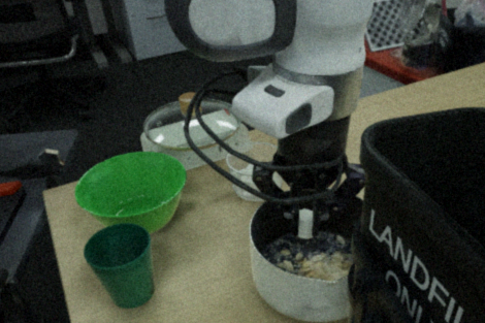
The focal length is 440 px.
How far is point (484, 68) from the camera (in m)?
1.044
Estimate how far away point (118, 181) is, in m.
0.692
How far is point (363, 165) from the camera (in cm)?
27.4
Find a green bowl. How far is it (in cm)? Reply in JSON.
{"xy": [147, 194], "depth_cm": 70.8}
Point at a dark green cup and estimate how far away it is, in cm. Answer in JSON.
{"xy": [133, 284], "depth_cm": 51.1}
